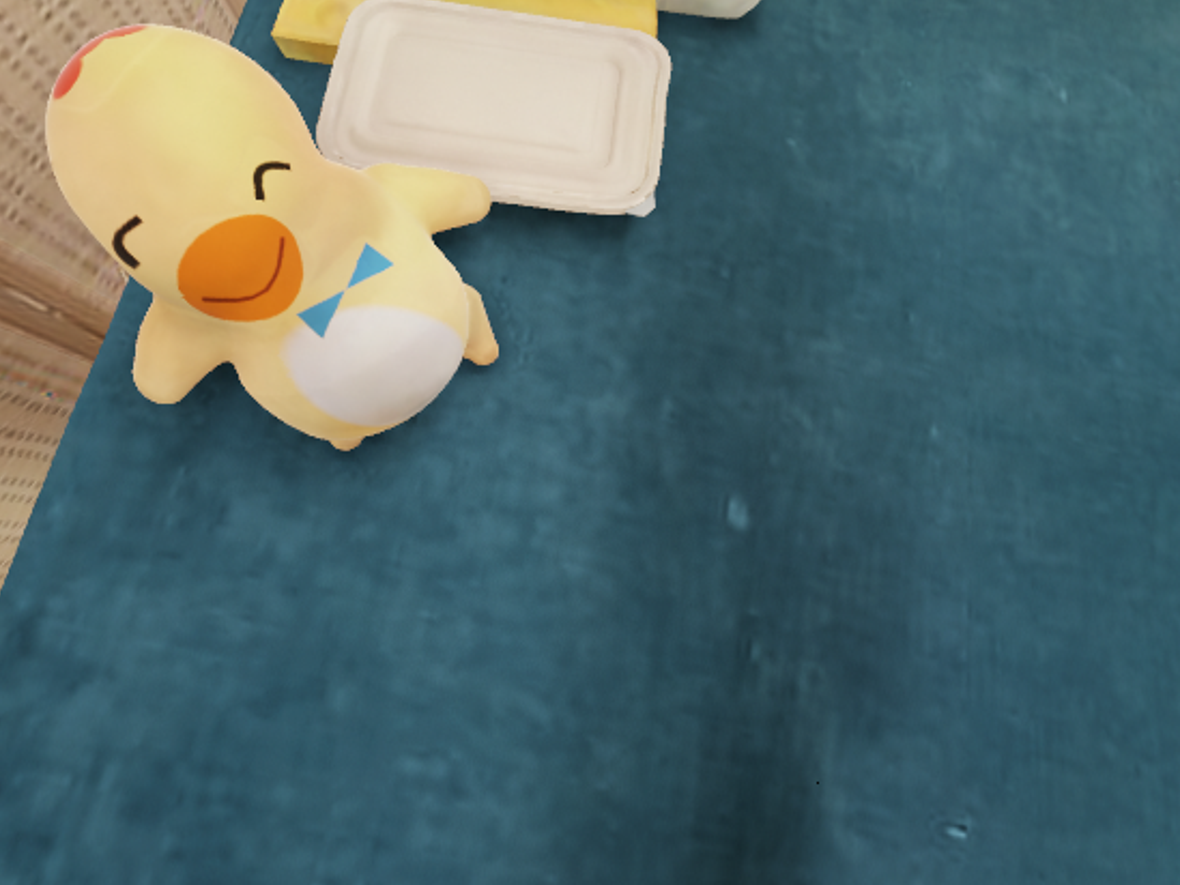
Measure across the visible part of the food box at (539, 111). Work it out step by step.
Actual size ≈ 18.9 cm
Opposite edges: (329, 80), (663, 130)
Apparent size = √((663 - 329)² + (130 - 80)²) = 338 px
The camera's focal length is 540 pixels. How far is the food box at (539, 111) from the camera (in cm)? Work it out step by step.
Depth = focal length × actual size / apparent size = 540 × 18.9 / 338 = 30.2 cm
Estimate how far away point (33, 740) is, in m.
0.251
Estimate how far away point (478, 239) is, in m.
0.323
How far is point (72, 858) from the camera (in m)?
0.241
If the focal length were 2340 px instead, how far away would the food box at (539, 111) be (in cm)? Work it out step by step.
Depth = focal length × actual size / apparent size = 2340 × 18.9 / 338 = 130.8 cm
